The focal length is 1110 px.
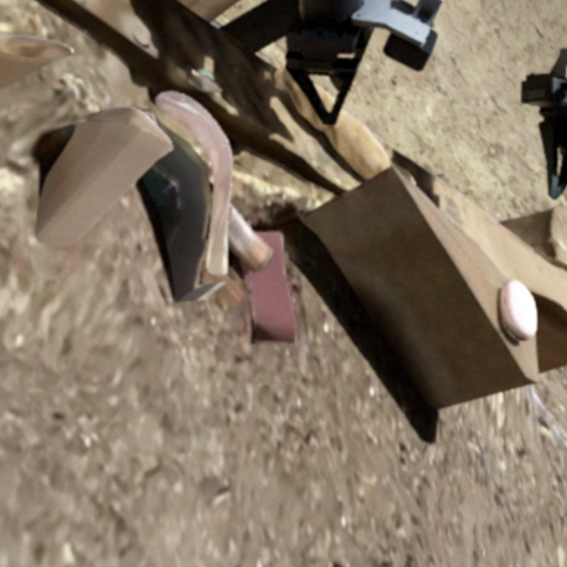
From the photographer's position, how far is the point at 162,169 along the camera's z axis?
939 mm

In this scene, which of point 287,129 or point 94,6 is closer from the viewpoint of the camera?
point 94,6

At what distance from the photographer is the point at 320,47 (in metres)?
1.006

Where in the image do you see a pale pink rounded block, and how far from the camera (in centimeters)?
[525,328], 111.6 centimeters

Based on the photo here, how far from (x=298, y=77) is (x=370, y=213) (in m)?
0.148

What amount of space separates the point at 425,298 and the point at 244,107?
26.4cm

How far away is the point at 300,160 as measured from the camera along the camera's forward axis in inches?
43.43

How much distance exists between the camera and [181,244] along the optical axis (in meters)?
0.939

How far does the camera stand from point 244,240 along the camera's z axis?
1.001 metres

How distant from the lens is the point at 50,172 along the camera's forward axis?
0.854 metres

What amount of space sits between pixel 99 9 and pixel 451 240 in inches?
15.81

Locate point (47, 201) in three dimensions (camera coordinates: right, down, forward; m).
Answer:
(-0.175, -0.060, 0.839)

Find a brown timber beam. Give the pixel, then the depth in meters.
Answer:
(153, 31), 0.975 meters

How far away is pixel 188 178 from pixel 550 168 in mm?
433

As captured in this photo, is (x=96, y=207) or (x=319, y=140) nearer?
(x=96, y=207)

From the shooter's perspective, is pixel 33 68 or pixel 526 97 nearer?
pixel 33 68

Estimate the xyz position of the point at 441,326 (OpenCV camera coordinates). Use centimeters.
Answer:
(16.2, 4.4, 113.1)

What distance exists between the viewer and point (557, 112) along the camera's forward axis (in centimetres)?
117.4

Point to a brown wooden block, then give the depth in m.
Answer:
[461,356], 1.144 m

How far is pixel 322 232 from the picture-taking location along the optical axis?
111.3cm
